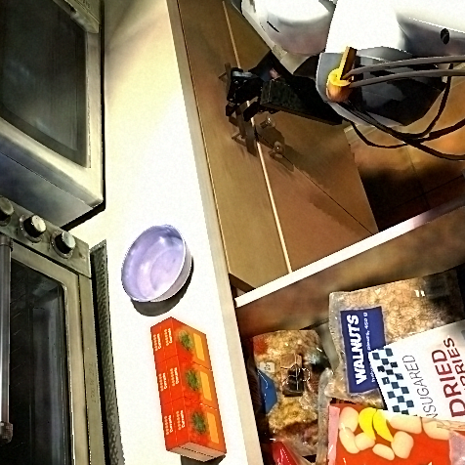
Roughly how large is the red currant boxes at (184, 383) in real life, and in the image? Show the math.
True span ≈ 17.3 cm
Opposite edges: (173, 317), (198, 459)
Span in the image = √((198 − 173)² + (459 − 317)²) = 144 px
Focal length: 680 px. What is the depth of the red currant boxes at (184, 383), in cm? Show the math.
Depth = focal length × true span ÷ span in the image = 680 × 17.3 ÷ 144 = 81.7 cm
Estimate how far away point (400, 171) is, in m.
1.873
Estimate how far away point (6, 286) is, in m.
0.823
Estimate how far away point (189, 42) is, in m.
1.258
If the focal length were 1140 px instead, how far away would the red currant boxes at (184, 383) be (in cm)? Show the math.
Depth = focal length × true span ÷ span in the image = 1140 × 17.3 ÷ 144 = 137.0 cm
